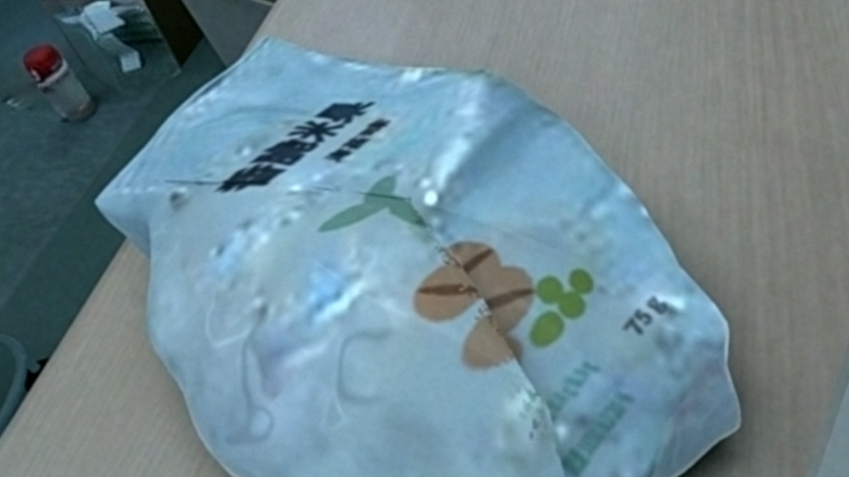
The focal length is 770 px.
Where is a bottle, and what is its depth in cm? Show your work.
Pixel: (48, 71)
Opposite edges: (33, 47), (80, 117)
Apparent span = sqrt((80 - 33)**2 + (117 - 47)**2) = 84 px
Actual span ~ 17.4 cm
Depth = focal length * actual span / apparent span = 770 * 17.4 / 84 = 159.5 cm
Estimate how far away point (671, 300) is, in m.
0.160
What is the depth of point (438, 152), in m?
0.183
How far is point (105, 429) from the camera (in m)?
0.204
